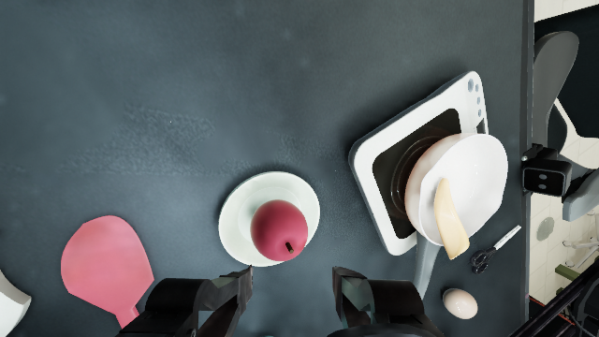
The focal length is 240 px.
**Question:** Guess how far the egg @ 455,302 is from the lens. Spell it out.
**Answer:** thirty-seven centimetres

**Question:** quick check: the surface at 237,284 or the toy apple @ 279,230 closer to cam?
**Answer:** the surface at 237,284

**Question:** Along the viewing direction, how far away is the pinkish red flat utensil @ 101,277? Spell it out.
**Answer:** twenty centimetres

